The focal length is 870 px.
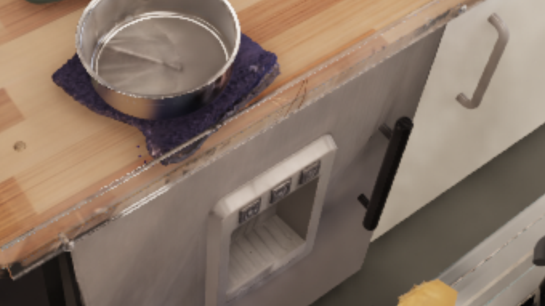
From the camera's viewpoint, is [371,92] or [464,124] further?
[464,124]

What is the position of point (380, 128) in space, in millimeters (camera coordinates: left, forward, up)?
(-91, 736, 20)

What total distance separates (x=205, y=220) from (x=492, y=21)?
0.317m

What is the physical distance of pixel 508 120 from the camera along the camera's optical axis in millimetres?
1052

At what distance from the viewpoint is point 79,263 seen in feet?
1.878

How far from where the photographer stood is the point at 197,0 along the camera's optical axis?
21.45 inches

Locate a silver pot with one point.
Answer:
[191, 32]

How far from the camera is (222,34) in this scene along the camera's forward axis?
54.7 cm

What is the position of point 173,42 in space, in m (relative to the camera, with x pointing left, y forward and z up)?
(0.062, 0.545, 0.069)

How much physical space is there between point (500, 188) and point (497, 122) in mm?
147

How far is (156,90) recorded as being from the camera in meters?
0.523

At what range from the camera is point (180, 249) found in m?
0.659

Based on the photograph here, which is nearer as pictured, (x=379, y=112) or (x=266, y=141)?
(x=266, y=141)

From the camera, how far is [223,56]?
539mm

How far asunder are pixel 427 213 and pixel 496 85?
247 mm

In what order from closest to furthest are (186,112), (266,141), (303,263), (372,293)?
(186,112) → (266,141) → (303,263) → (372,293)

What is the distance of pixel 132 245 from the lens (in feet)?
1.978

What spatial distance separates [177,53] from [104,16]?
50 mm
